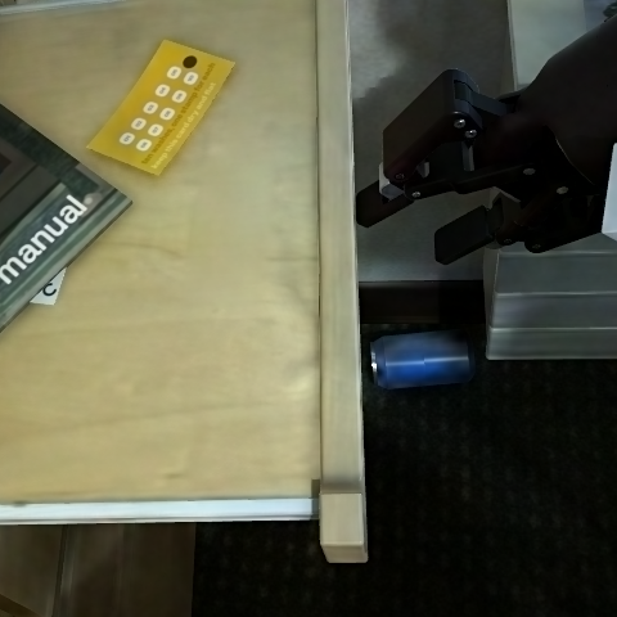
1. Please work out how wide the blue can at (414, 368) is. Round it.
6 centimetres
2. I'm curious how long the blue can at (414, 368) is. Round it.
12 centimetres
